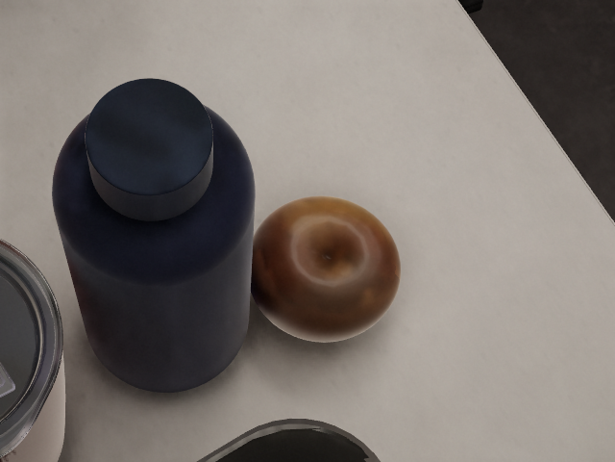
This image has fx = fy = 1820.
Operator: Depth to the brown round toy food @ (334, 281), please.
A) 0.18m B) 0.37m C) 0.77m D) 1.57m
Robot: C
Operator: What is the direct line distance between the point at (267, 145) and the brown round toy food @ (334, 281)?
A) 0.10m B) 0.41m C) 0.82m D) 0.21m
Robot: A
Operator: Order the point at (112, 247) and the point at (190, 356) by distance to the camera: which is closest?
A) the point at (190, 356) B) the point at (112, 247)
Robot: B
